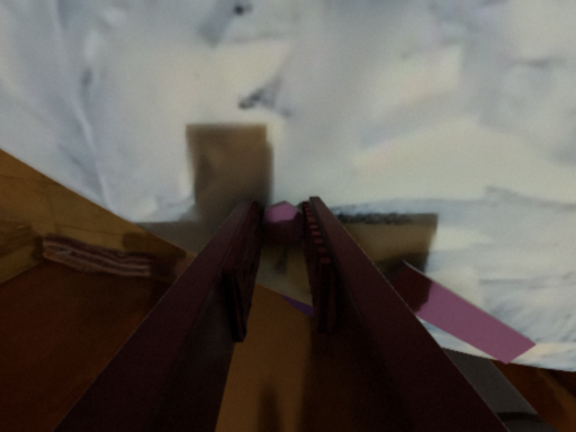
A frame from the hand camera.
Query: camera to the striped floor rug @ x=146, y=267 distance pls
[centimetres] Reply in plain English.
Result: The striped floor rug @ x=146, y=267 sits 91.8 centimetres from the camera.
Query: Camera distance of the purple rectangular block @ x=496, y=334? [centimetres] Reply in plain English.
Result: From the viewpoint of this photo, the purple rectangular block @ x=496, y=334 is 10.3 centimetres away.
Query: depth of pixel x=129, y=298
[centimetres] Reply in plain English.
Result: The distance from the camera to pixel x=129, y=298 comes out to 84.8 centimetres.
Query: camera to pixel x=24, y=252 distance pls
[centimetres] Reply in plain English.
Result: The photo places pixel x=24, y=252 at a depth of 83.8 centimetres.
